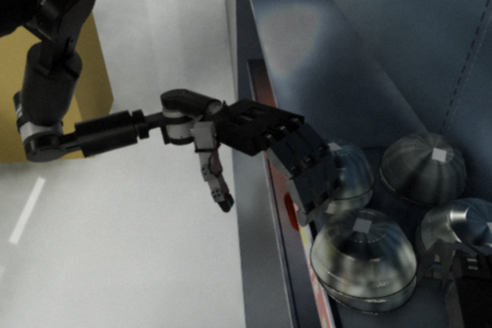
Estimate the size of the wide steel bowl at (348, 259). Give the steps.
Actual size ≈ 13.3 cm
Opposite edges: (346, 295), (386, 215)
Size in the image = √((386 - 346)² + (295 - 215)²) = 89 px
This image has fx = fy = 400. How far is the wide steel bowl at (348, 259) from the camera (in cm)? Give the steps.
Distance = focal length × actual size / size in the image = 400 × 13.3 / 89 = 59.8 cm
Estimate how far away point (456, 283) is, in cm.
39.2
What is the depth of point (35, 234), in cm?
180.2
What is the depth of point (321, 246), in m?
0.600
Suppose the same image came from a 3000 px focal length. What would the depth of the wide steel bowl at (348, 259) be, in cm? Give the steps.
Distance = focal length × actual size / size in the image = 3000 × 13.3 / 89 = 448.3 cm
